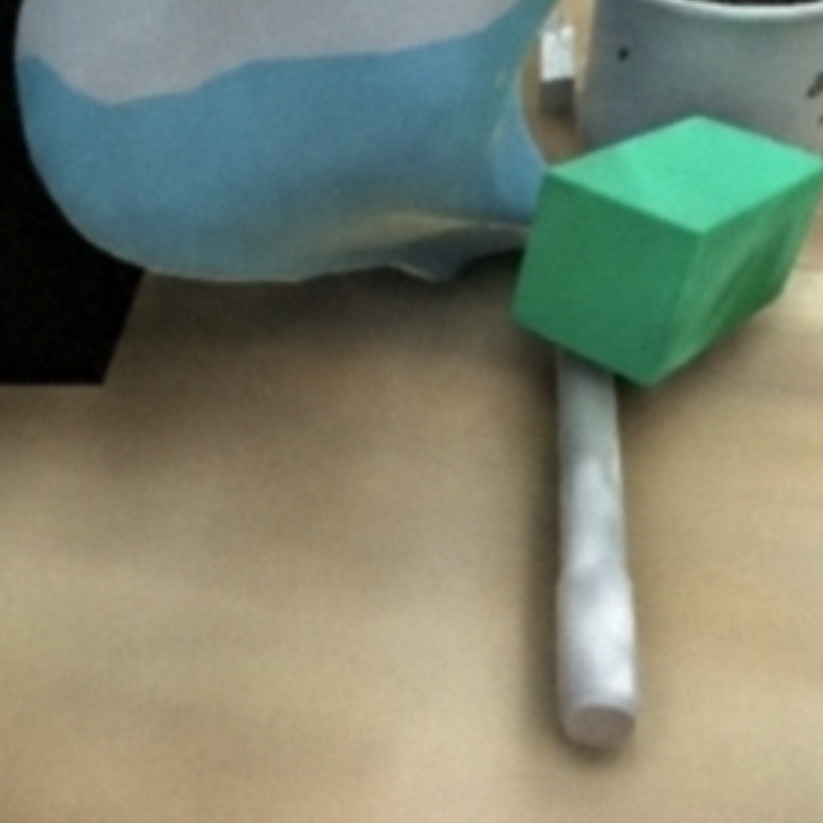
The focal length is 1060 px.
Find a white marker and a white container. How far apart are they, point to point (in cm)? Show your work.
White marker: at (597, 606), depth ≈ 19.5 cm
White container: at (794, 82), depth ≈ 28.6 cm
Difference in the image plane ≈ 14.7 cm
Depth difference = 28.6 − 19.5 = 9.1 cm
Distance = √(difference in the image plane² + depth difference²) = √(14.7² + 9.1²) = 17.3 cm
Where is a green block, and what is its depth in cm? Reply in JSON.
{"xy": [659, 288], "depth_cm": 21.8}
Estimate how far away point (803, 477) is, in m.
0.235
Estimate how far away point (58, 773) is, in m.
0.196
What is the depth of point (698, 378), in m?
0.258
